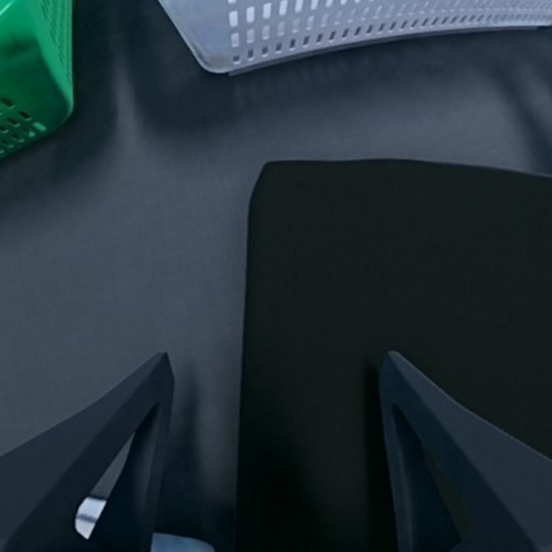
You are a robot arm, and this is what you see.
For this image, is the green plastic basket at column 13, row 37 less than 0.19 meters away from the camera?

Yes.

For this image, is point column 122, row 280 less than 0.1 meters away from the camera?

No.

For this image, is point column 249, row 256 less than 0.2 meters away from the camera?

Yes.

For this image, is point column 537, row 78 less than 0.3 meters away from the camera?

Yes.

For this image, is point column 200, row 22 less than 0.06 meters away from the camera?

No.

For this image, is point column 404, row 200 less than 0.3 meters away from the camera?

Yes.

